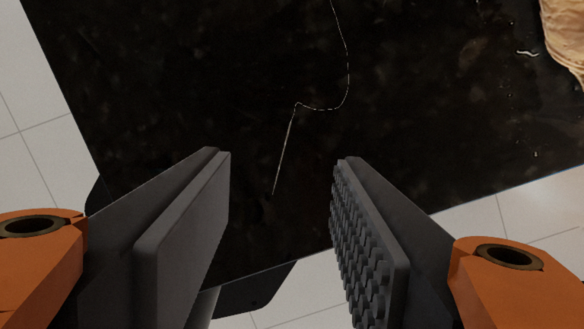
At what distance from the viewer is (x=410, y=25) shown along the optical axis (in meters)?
0.180

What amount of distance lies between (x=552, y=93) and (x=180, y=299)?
19.1cm

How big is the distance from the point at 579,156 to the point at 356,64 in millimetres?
115

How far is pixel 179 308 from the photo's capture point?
0.063m

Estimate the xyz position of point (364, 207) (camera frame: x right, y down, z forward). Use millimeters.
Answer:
(12, 7, 71)

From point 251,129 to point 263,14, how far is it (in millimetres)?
51

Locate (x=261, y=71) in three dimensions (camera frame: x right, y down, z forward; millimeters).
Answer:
(-13, -42, 184)

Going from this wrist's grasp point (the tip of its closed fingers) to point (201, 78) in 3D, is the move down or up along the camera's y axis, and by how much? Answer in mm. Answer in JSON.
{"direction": "up", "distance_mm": 46}

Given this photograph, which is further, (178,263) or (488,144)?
(488,144)

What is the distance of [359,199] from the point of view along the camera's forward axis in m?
0.076

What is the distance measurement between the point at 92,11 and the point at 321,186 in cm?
12.7

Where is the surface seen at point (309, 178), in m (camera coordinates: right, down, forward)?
(0.008, 0.007, 0.194)

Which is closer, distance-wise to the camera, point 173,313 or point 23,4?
point 173,313

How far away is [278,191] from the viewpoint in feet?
0.641

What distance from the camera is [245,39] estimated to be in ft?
0.594

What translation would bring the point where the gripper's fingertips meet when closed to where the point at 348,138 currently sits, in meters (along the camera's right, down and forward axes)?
(0.029, -0.019, 0.079)

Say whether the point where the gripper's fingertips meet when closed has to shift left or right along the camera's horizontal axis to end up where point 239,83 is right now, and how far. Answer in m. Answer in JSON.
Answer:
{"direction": "left", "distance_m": 0.020}

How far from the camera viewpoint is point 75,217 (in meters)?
0.043

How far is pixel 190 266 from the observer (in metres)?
0.069

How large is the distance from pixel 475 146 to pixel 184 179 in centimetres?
15.7

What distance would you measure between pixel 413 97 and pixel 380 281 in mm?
149

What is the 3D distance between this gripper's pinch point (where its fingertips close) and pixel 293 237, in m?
0.093

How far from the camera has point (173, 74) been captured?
0.603ft

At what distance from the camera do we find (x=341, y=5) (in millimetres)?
178

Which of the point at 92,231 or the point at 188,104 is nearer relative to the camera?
the point at 92,231
